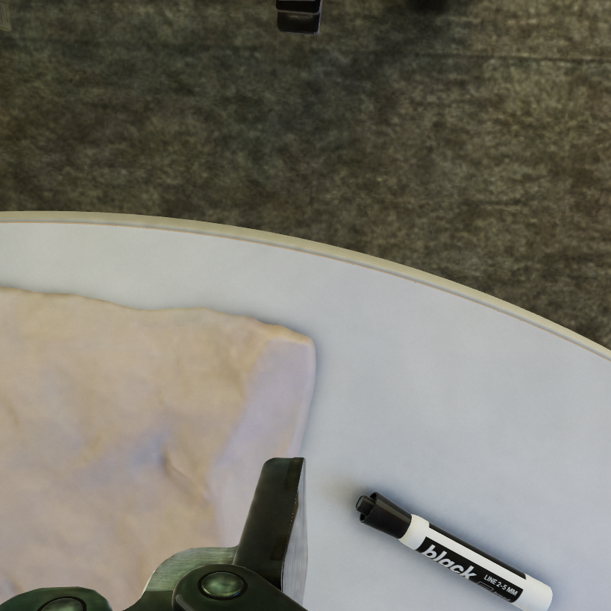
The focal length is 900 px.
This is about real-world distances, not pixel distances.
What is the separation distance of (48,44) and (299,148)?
0.338 m

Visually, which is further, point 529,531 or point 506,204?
point 506,204

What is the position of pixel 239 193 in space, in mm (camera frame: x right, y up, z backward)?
(-86, 146, -1179)

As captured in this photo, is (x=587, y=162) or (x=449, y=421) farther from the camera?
(x=587, y=162)

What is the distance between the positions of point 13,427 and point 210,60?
0.762 meters

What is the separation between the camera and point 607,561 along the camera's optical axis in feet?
1.660

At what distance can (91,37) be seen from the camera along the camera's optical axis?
44.93 inches

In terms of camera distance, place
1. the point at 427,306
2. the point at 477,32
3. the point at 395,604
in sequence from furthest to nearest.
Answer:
the point at 477,32, the point at 395,604, the point at 427,306

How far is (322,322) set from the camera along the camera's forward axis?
479mm

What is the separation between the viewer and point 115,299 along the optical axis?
0.478 meters

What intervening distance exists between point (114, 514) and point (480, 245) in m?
0.794

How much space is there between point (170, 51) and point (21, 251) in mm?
730

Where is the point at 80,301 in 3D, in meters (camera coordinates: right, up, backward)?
(-0.118, 0.002, -0.475)

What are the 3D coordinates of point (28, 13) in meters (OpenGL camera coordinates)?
(-0.343, 0.363, -1.136)

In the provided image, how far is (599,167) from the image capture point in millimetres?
1163

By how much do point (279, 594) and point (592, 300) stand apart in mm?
1161

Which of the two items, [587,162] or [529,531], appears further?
[587,162]

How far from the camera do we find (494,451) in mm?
493

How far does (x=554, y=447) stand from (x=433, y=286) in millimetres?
114

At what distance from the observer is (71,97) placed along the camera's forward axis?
1.157 meters

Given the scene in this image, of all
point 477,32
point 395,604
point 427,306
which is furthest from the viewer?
point 477,32

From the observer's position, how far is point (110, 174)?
46.32 inches

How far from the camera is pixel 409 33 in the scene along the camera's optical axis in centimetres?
113.3
